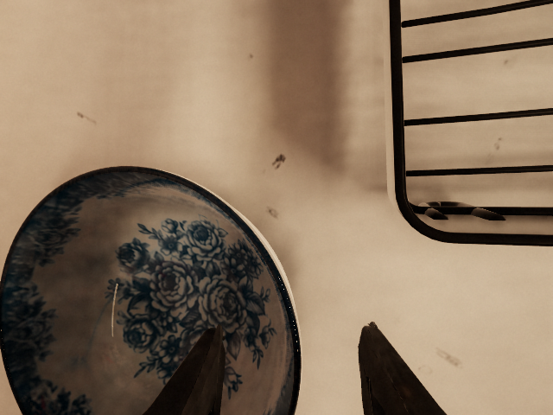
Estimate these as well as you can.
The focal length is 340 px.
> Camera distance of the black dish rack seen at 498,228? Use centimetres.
Around 7.3 centimetres
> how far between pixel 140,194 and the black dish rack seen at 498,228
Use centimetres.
Around 11.5 centimetres
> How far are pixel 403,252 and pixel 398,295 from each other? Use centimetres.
Around 1.9 centimetres
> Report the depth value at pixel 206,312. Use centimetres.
Around 15.8 centimetres
